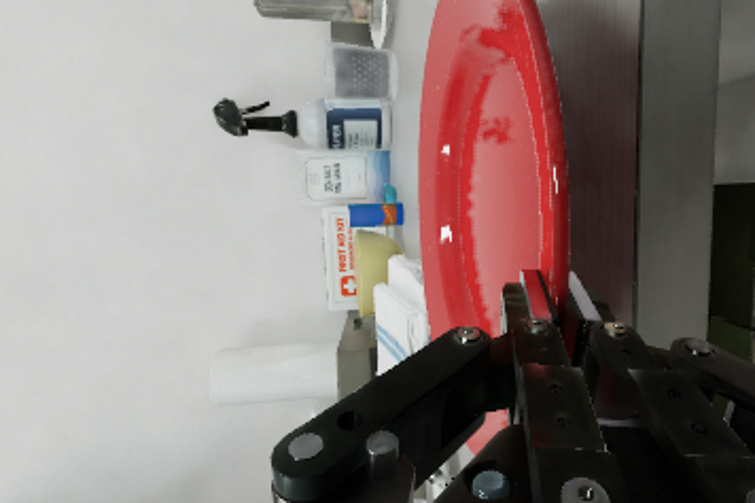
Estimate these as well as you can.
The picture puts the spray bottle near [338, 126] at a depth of 814 mm.
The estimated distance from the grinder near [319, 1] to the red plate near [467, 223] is 639 mm.
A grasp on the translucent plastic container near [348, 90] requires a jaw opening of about 115 mm.
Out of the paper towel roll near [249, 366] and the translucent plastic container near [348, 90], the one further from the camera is the paper towel roll.
